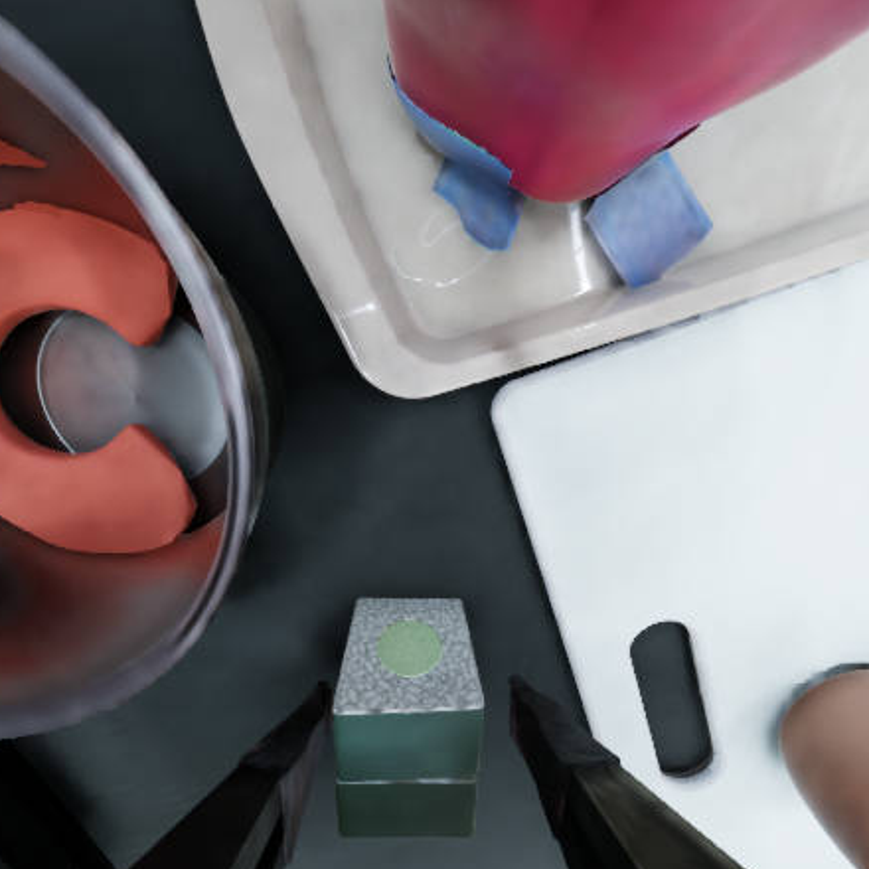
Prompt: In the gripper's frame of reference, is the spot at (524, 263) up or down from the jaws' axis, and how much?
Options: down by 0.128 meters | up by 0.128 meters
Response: up by 0.128 meters

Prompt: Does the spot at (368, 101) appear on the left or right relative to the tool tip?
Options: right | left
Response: left

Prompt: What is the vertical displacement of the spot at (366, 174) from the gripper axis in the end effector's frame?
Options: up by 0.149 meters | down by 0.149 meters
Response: up by 0.149 meters

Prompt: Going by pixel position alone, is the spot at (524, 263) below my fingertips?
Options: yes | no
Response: no

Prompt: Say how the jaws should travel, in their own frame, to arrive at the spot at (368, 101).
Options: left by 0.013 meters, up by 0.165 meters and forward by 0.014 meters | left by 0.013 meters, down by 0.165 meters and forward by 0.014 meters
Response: left by 0.013 meters, up by 0.165 meters and forward by 0.014 meters

